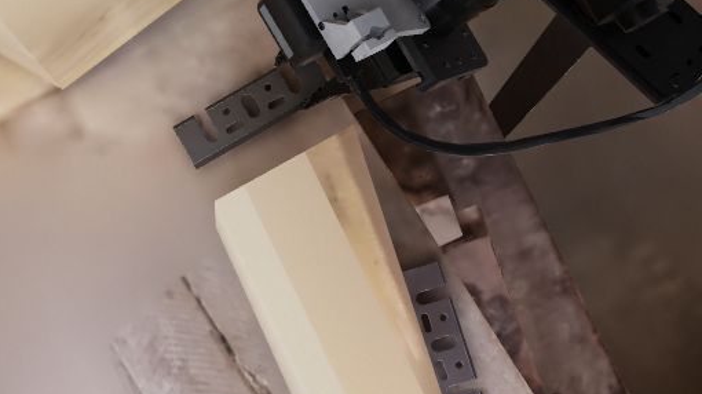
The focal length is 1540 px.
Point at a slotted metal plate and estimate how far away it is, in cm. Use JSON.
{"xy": [200, 156], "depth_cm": 90.8}
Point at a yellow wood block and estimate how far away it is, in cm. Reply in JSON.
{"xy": [346, 303], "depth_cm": 70.1}
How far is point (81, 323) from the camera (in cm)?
90.4
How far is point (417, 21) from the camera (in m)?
0.811
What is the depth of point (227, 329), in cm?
90.1
